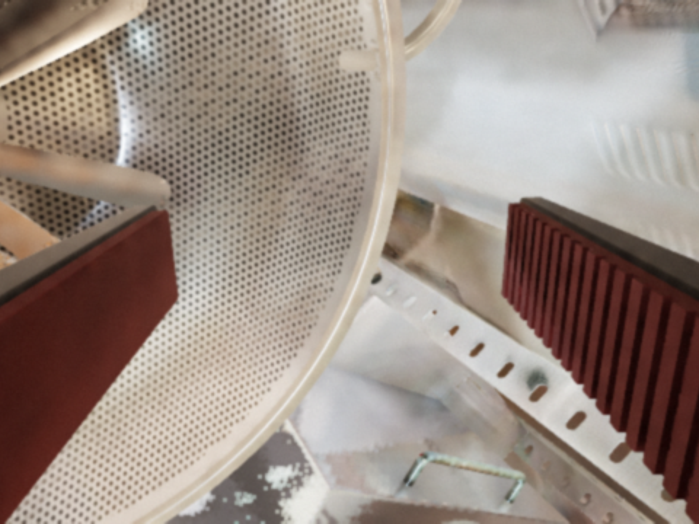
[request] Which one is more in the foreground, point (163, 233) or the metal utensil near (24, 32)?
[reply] point (163, 233)
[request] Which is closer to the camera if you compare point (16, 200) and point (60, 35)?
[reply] point (60, 35)
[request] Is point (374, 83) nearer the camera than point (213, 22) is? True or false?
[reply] true
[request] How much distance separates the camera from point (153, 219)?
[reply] 4.1 inches
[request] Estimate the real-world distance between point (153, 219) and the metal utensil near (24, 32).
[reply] 4.0 inches
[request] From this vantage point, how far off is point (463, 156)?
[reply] 23.3 inches
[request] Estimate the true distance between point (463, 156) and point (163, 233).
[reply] 20.5 inches
